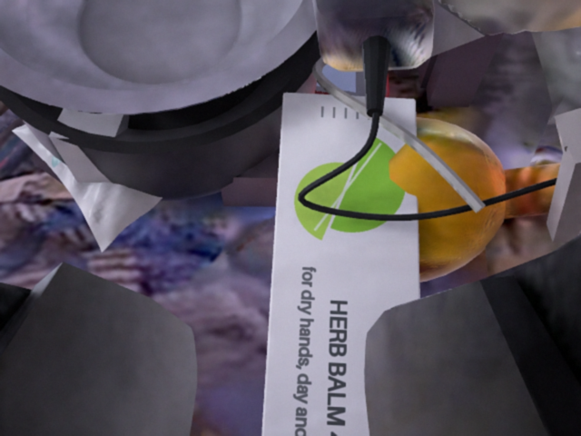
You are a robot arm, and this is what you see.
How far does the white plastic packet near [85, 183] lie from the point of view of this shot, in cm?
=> Roughly 24.3 centimetres.
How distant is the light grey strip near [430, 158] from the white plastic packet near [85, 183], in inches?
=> They're about 5.5 inches apart.
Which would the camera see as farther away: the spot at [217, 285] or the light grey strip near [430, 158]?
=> The spot at [217, 285] is the farther one.
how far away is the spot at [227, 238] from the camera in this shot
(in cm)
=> Approximately 26.6 centimetres.
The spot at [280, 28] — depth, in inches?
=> The spot at [280, 28] sits about 9.0 inches away.
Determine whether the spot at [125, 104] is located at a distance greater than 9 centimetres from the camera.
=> yes
